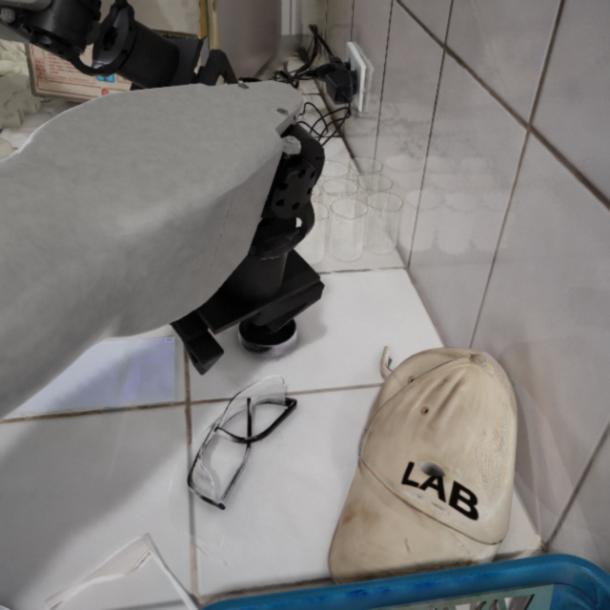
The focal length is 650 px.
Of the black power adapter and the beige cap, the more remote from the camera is the black power adapter.
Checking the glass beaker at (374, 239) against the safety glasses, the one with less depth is the safety glasses.
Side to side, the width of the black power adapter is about 4.8 cm.
